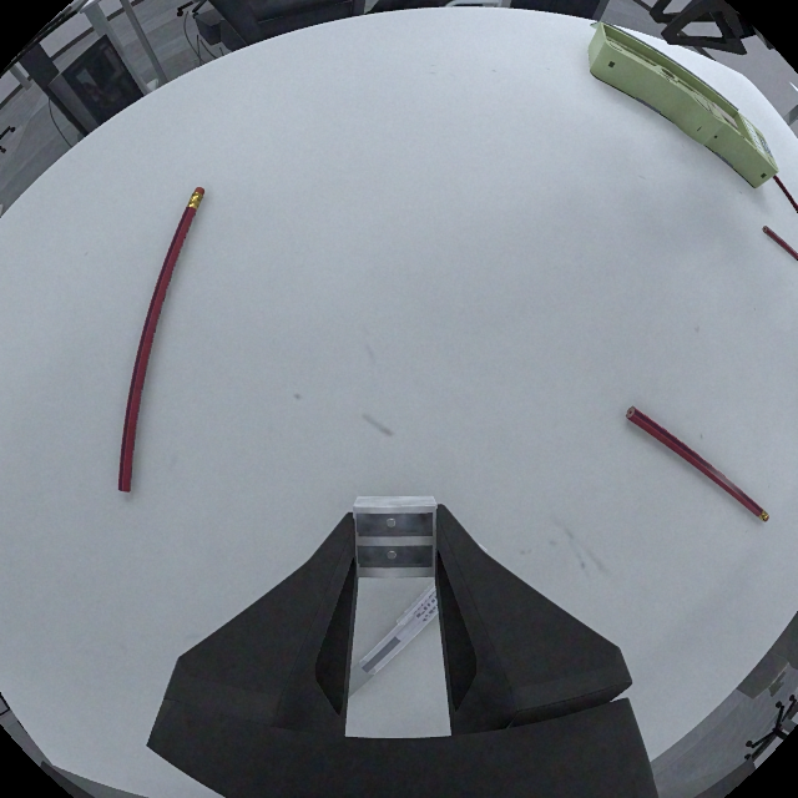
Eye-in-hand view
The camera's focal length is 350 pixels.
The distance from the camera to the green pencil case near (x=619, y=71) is 19.1 cm.
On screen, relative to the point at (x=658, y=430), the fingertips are lower.
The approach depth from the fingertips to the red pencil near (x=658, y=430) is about 5.8 cm.
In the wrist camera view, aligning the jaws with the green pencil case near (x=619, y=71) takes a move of 21.9 cm right and 29.3 cm up.
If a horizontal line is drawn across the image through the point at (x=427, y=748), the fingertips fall above it.
